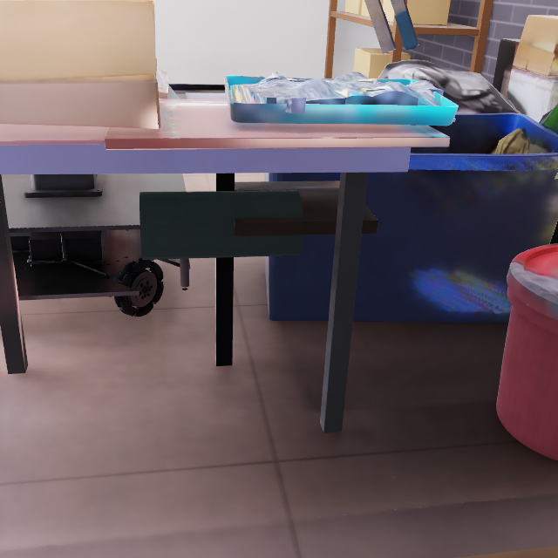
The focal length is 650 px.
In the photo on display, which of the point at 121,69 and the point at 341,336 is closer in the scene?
the point at 121,69

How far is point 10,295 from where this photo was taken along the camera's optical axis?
50.43 inches

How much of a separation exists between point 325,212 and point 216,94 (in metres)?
0.285

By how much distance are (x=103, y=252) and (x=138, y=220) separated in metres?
0.246

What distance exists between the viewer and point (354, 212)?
40.94 inches

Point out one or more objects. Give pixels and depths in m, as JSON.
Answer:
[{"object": "cyan tray", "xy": [349, 114], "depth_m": 0.826}]

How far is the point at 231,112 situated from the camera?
0.817 meters

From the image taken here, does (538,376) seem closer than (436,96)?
No

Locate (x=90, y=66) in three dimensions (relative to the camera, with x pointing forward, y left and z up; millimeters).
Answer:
(727, 210, 236)

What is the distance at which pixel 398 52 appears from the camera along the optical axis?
253.7cm

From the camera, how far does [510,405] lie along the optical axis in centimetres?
123.5

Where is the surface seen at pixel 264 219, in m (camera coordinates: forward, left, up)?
(1.126, 0.025, 0.103)

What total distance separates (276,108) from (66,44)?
25.3 centimetres

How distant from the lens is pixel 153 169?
3.137 ft

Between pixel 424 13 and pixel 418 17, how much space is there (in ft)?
0.080

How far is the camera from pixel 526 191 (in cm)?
148.8

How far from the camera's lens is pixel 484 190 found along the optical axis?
148.2cm

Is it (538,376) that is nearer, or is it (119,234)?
(538,376)
